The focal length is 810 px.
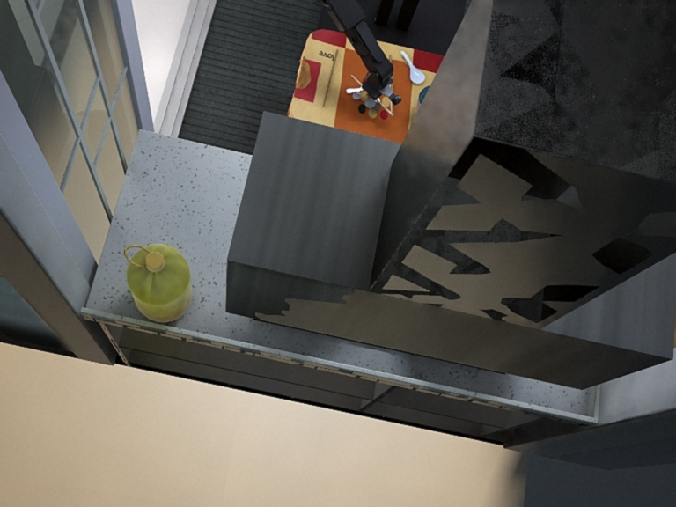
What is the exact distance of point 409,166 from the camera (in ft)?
4.516

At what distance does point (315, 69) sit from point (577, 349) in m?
1.685

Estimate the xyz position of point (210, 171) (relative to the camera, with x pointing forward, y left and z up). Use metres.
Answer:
(2.519, 0.398, 0.258)

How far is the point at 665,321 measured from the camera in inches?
64.32

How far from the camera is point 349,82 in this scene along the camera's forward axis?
298.8 centimetres

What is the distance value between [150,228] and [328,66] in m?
0.992

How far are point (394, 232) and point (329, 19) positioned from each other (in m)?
2.229

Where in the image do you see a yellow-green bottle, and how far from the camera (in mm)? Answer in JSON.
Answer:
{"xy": [163, 292], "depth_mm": 2096}

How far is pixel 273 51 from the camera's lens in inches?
141.44

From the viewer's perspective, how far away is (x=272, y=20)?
11.941 feet

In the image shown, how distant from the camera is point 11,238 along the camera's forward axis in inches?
65.17

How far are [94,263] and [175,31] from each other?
1.511 meters

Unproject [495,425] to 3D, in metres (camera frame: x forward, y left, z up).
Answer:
(2.786, -0.544, -0.596)

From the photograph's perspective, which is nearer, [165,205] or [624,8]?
[624,8]

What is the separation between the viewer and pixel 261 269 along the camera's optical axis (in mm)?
1995

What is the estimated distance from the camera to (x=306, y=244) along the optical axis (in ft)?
5.177

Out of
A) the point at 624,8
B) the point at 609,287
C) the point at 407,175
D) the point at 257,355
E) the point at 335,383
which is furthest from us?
the point at 335,383

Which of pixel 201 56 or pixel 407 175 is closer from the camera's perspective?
pixel 407 175
